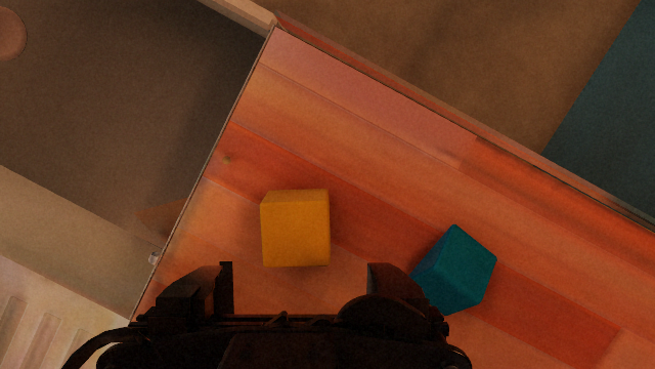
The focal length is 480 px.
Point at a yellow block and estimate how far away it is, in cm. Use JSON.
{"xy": [300, 242], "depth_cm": 20.9}
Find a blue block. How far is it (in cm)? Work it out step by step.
Position in the image: (441, 274)
Edges: (428, 251), (482, 297)
Apparent size = √((482 - 428)² + (297 - 251)²) = 71 px
Actual size ≈ 3.2 cm
Depth = focal length × actual size / apparent size = 480 × 3.2 / 71 = 21.6 cm
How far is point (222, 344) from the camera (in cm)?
13.1
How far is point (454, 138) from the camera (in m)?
0.23
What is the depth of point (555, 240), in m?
0.24
